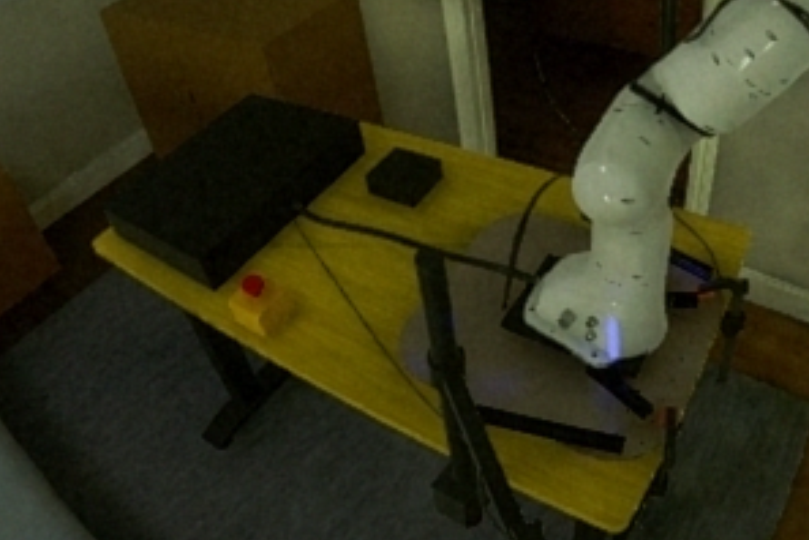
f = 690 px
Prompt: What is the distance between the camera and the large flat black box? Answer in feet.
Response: Approximately 4.7 feet.

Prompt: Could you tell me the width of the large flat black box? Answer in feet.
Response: Approximately 1.6 feet.

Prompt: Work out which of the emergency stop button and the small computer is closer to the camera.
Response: The emergency stop button.

